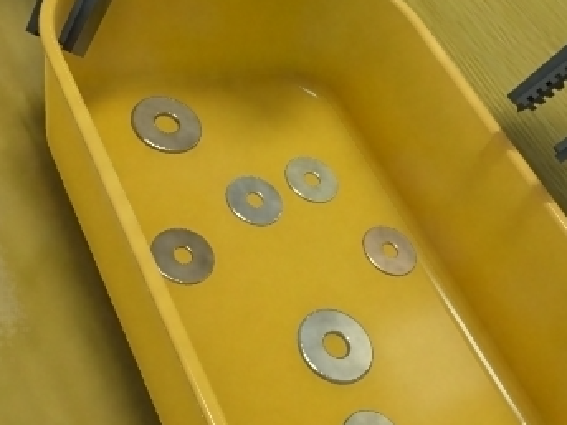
Question: what depth is the yellow plastic tray at [311, 48] at
Measure in mm. Leave out the unit.
Answer: 368

Question: the surface at [156, 318] further from lens than the surface at [339, 407]
Write 1 for yes and 0 for no.
Answer: 0

Question: From the camera, how far is the surface at [486, 202]? Measure in mm. Leave out the unit.
Answer: 318

Question: The surface at [483, 265] closer than 660 mm to the lens? Write 1 for yes and 0 for no.
Answer: 1

